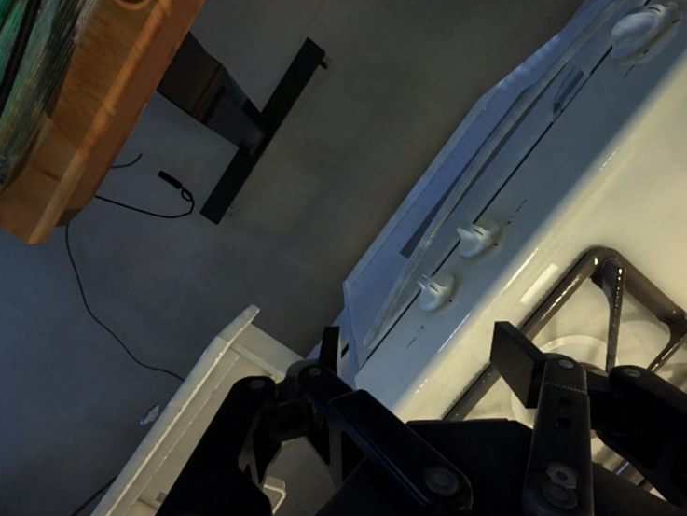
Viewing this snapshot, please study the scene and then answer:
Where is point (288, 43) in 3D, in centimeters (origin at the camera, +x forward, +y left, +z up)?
(119.3, 17.1, 67.5)

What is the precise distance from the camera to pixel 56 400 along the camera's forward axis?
1314 mm

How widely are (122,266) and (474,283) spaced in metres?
1.306

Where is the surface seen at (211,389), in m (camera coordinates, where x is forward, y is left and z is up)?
(0.434, 0.171, -0.175)

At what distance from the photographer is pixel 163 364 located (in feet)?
4.262

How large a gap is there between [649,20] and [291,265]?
3.519 feet

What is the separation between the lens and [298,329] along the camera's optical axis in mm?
1285

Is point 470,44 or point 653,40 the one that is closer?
point 653,40

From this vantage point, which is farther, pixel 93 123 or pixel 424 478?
pixel 93 123

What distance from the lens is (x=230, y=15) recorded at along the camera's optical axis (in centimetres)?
118.7

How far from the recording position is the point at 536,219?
0.321 metres

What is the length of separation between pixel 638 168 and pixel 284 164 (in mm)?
1057

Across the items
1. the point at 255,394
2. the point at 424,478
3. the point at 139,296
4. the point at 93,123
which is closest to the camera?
the point at 424,478

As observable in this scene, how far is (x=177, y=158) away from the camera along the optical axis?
1.228 m

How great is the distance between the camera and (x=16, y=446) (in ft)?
4.373

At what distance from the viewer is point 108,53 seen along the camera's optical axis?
43.1 centimetres

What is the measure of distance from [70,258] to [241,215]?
627 mm
